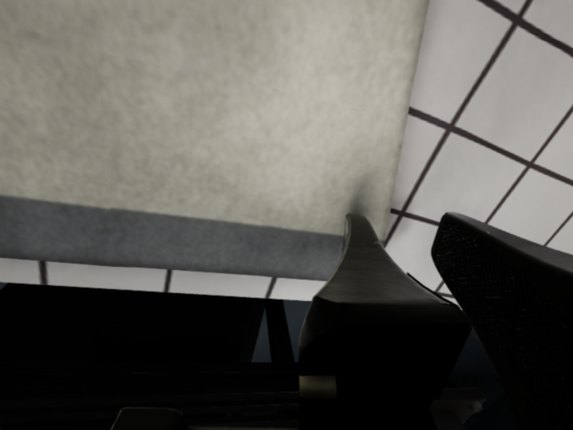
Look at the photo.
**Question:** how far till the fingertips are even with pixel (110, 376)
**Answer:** approx. 0.030 metres

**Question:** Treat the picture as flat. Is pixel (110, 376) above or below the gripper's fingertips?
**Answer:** below

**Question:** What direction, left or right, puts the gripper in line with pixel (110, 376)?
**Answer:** left

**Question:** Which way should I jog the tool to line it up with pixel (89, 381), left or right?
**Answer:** left

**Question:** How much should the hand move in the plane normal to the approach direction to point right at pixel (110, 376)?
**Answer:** 0.195 metres to the left / 0.160 metres down

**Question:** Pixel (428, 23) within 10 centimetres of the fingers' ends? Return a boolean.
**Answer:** true

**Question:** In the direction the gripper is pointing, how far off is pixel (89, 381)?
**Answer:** approx. 0.024 metres

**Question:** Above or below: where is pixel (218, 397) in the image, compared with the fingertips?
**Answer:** below

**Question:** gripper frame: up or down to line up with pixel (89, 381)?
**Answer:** down

